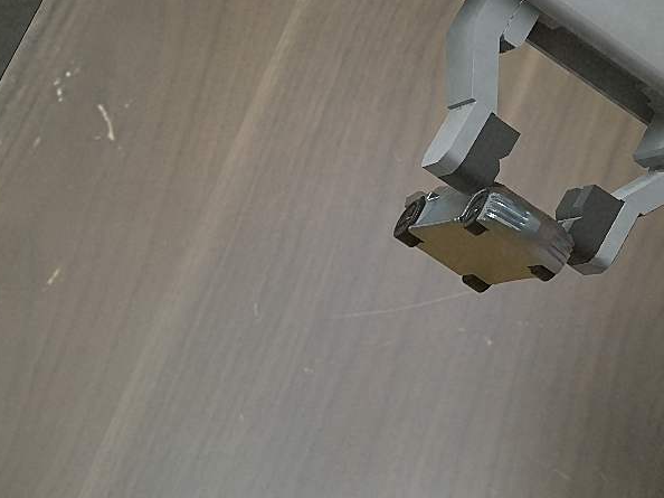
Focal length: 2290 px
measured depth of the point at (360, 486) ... 881 mm
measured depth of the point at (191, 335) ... 922 mm
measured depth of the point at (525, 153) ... 977 mm
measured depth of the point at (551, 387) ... 908 mm
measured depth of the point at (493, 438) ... 894 mm
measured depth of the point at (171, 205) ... 960 mm
